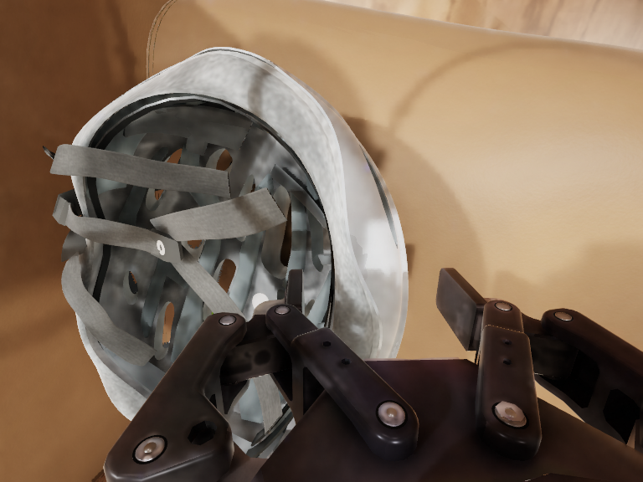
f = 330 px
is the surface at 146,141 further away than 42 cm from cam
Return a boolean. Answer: False
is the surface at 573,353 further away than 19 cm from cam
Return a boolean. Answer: False
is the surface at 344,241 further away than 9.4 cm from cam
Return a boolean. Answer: True
